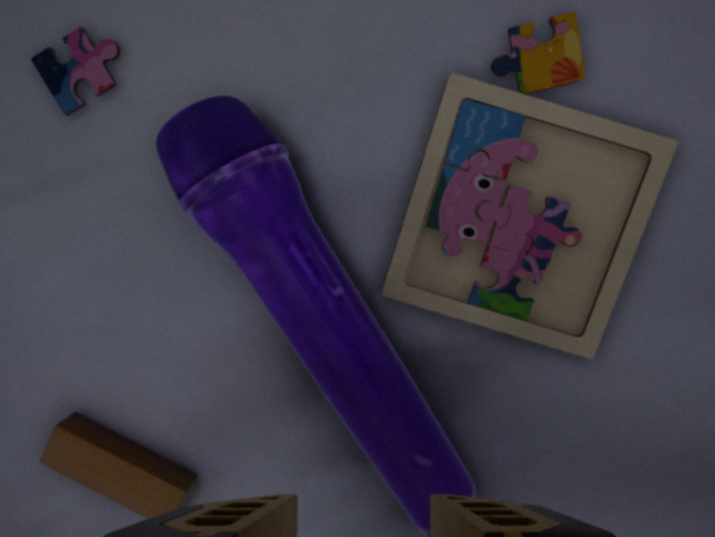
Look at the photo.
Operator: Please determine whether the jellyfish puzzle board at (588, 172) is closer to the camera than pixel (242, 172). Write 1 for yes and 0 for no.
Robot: 0
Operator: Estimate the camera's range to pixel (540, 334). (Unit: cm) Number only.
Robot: 21.1
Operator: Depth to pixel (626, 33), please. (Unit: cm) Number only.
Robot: 19.4
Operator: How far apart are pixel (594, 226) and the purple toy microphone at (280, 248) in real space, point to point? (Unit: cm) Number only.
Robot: 14.7
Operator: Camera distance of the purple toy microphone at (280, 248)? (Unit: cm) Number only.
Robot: 17.6
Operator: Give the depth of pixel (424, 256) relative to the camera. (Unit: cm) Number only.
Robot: 21.2
